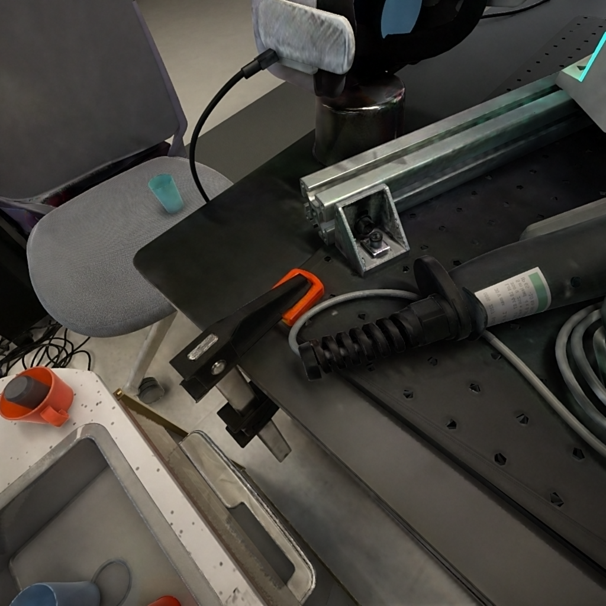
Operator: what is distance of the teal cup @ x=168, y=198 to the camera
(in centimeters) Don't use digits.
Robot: Sixty-six centimetres
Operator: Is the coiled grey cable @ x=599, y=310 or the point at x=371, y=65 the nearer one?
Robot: The coiled grey cable @ x=599, y=310
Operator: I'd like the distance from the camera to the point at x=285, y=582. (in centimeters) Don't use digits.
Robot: Thirty-seven centimetres
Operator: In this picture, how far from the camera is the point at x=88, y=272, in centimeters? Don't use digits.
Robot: Sixty-two centimetres
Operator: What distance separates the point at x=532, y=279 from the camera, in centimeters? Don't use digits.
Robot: Eighteen centimetres
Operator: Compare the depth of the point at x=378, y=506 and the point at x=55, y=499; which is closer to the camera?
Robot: The point at x=55, y=499
